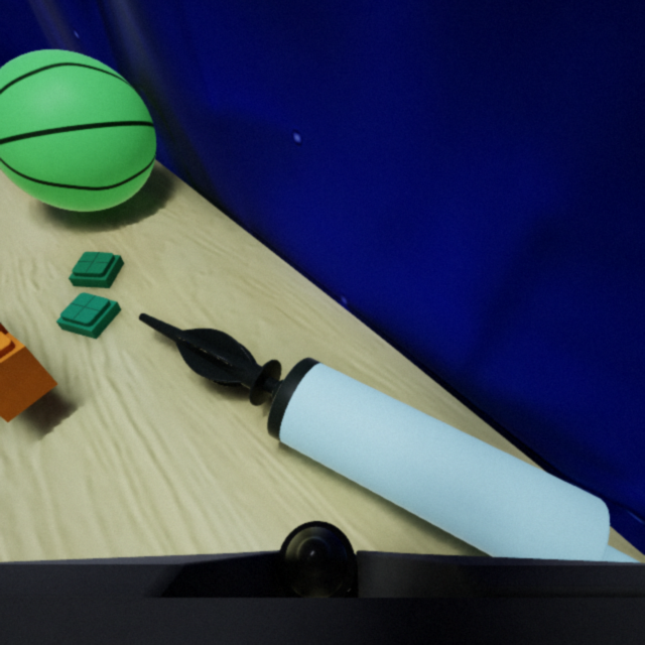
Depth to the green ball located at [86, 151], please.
13.5 inches.
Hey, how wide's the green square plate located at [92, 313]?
1.3 inches.
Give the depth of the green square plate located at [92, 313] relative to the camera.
12.4 inches.
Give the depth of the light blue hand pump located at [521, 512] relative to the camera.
7.5 inches.
